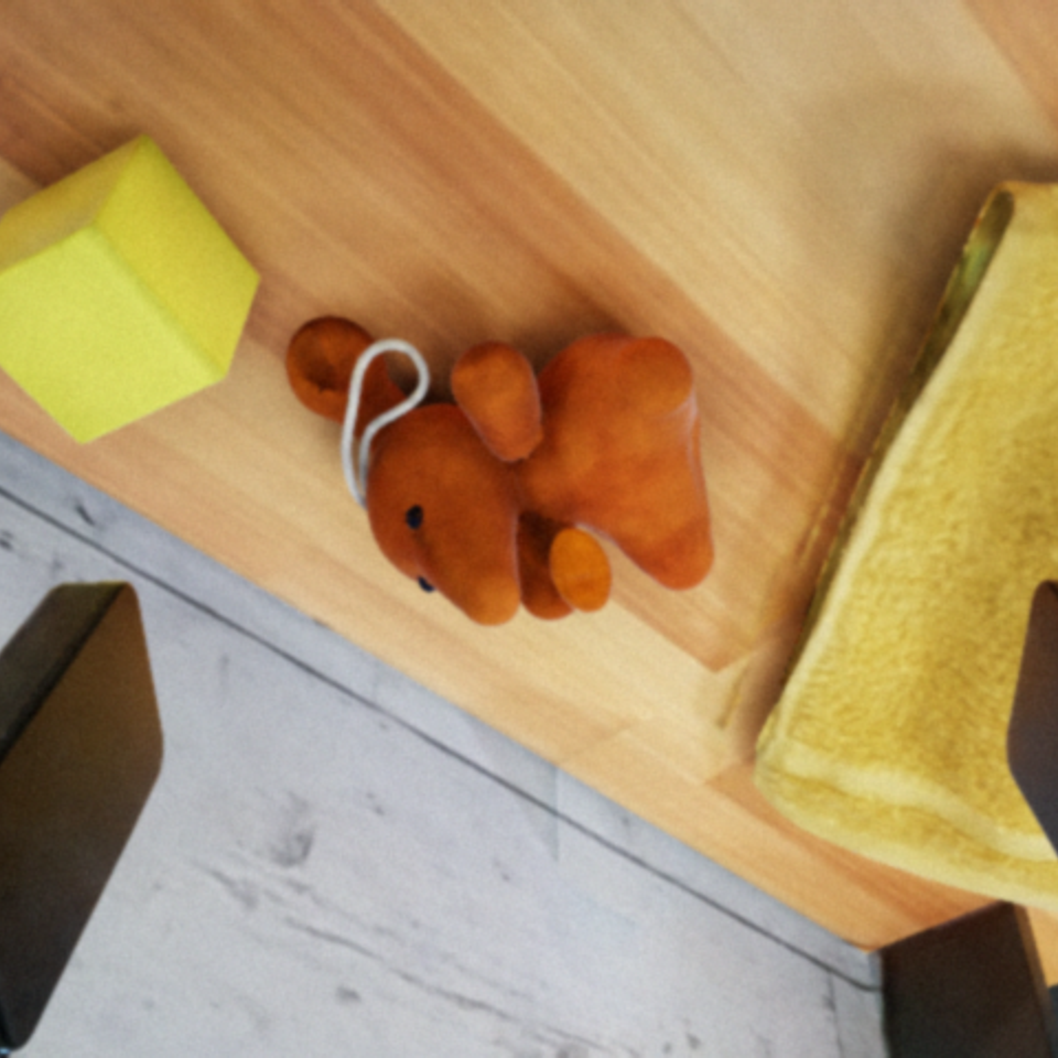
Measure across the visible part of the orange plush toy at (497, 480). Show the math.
True size ≈ 4.4 cm
Edge pixels: (489, 627), (506, 344)
Apparent size = √((506 − 489)² + (627 − 344)²) = 284 px
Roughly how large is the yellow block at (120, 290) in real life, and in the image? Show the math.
True size ≈ 4.0 cm
Edge pixels: (11, 376), (213, 218)
Apparent size = √((213 − 11)² + (376 − 218)²) = 256 px
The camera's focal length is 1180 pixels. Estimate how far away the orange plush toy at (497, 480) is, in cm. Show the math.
Distance from the camera = focal length × true size ÷ apparent size = 1180 × 4.4 ÷ 284 = 18.3 cm
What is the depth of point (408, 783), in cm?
25.6
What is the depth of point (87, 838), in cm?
10.0
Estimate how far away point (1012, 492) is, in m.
0.214
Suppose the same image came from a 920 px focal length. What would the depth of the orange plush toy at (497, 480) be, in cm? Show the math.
Distance from the camera = focal length × true size ÷ apparent size = 920 × 4.4 ÷ 284 = 14.3 cm
